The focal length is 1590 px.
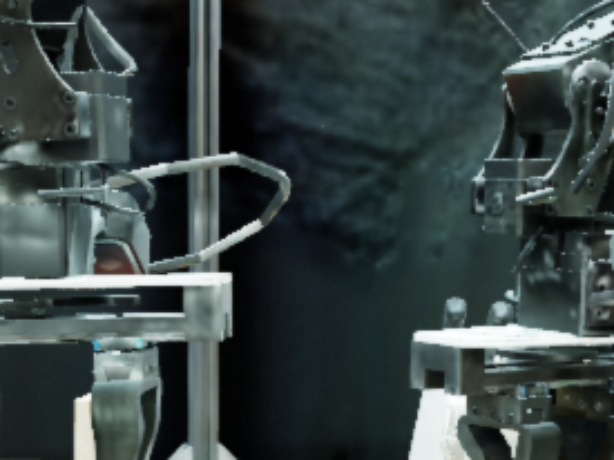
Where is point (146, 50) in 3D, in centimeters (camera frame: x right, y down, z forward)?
(-12.7, -14.2, 126.7)

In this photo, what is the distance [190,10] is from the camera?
1.263 m

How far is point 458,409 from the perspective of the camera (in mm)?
1099

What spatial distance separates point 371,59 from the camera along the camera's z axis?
51.86 inches

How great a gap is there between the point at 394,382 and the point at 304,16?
31.1cm

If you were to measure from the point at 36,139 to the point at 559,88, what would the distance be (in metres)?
0.253

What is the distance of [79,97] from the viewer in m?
0.612

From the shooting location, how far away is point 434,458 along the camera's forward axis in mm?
1129

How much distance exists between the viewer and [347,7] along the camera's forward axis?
4.301 feet

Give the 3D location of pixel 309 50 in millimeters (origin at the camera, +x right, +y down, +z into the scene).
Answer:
(2, -146, 1303)

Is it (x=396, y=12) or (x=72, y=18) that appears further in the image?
(x=396, y=12)

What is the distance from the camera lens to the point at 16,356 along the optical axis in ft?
4.084

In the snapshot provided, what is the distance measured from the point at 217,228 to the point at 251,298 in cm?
7.1

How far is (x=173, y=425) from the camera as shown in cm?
127.9

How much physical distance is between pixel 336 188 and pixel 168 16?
194mm

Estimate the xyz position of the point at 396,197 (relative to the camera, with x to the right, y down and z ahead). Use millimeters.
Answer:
(74, -27, 1325)

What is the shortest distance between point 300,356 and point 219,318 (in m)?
0.690

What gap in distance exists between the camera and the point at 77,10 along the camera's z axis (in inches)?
25.79

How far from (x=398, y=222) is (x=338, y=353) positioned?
0.395 feet
